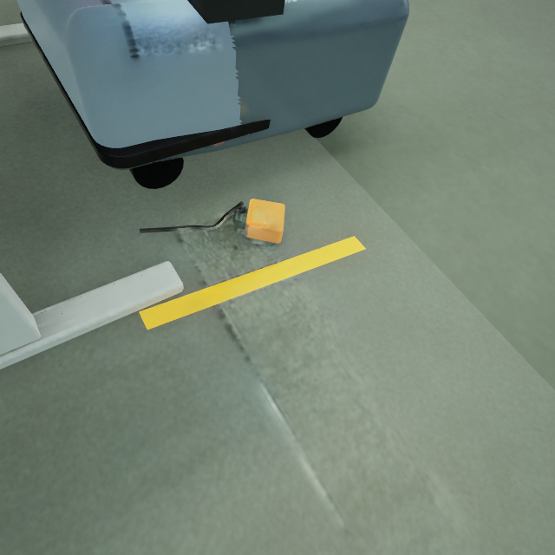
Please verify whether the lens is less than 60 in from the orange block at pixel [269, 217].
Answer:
Yes.
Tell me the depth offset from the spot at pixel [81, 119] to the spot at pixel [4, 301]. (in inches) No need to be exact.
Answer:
Approx. -9 in.
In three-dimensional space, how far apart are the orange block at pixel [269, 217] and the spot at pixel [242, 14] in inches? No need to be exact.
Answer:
Approx. 15 in.
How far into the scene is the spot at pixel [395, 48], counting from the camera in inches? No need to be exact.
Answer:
Approx. 37 in.
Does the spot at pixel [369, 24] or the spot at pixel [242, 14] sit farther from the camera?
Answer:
The spot at pixel [369, 24].
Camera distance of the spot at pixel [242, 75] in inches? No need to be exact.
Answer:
Approx. 31 in.
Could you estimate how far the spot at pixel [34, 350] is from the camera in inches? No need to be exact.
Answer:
Approx. 28 in.
